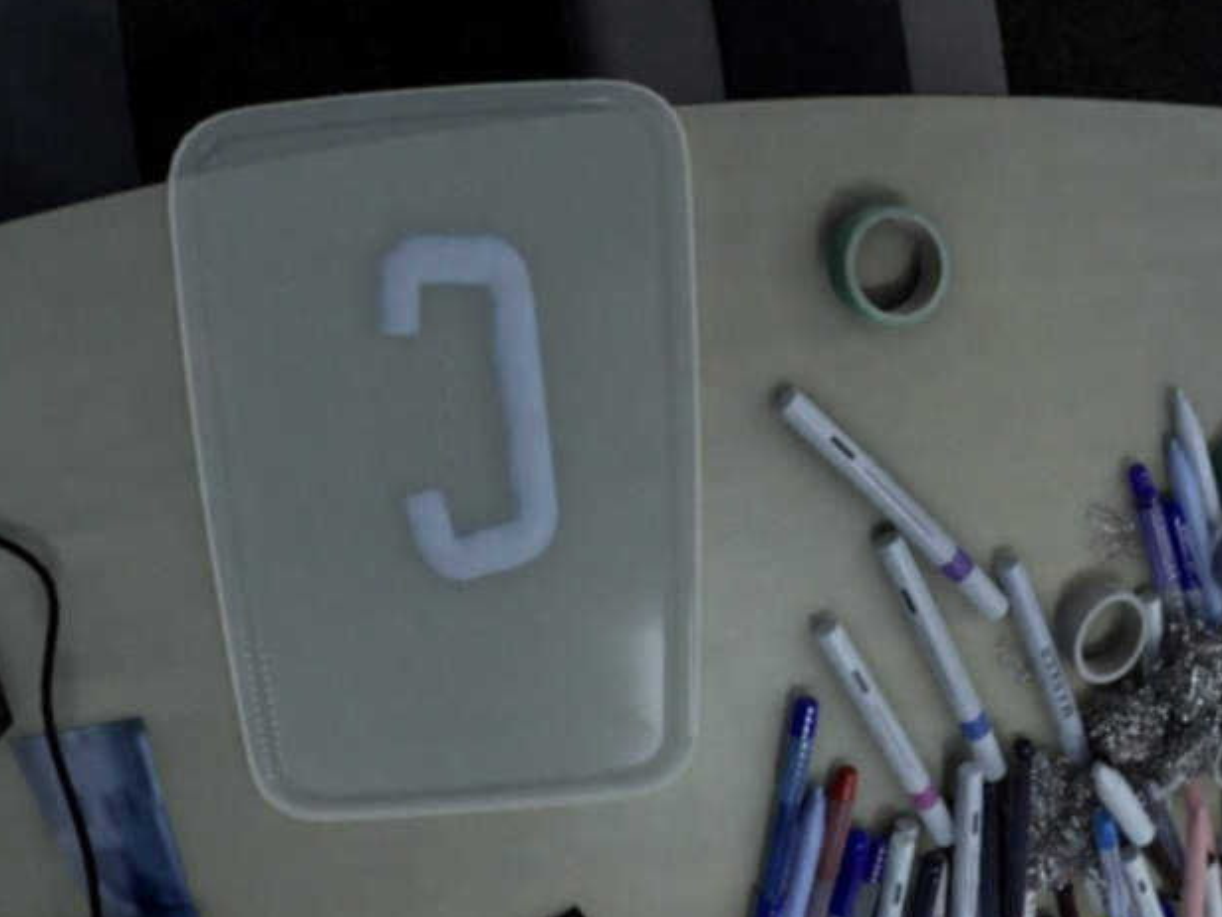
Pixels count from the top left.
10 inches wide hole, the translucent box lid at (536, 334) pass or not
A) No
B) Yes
B)

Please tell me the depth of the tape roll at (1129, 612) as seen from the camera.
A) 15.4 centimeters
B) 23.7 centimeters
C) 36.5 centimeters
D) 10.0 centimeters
C)

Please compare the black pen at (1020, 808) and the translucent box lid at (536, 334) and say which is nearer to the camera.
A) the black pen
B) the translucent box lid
B)

